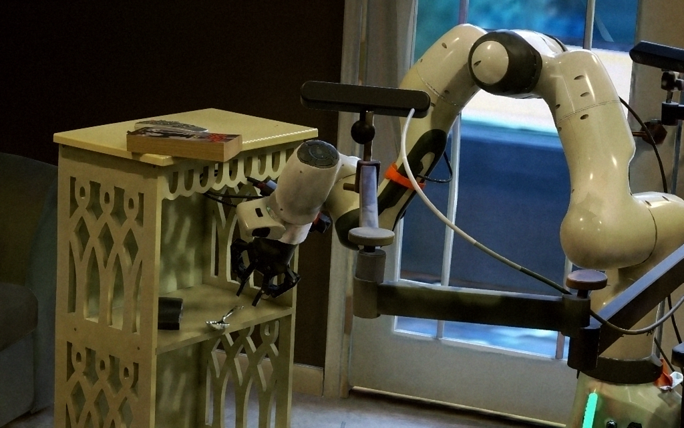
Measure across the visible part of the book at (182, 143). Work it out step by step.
Actual size ≈ 19.7 cm
Endpoints: (126, 139), (242, 149)
Size in the image = √((242 - 126)² + (149 - 139)²) = 116 px
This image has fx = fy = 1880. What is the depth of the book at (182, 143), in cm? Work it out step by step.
Distance from the camera = focal length · actual size / size in the image = 1880 · 19.7 / 116 = 319.3 cm
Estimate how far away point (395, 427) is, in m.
5.23
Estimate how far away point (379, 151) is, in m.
5.26
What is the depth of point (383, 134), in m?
5.25
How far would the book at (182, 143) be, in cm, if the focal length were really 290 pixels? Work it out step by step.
Distance from the camera = focal length · actual size / size in the image = 290 · 19.7 / 116 = 49.2 cm
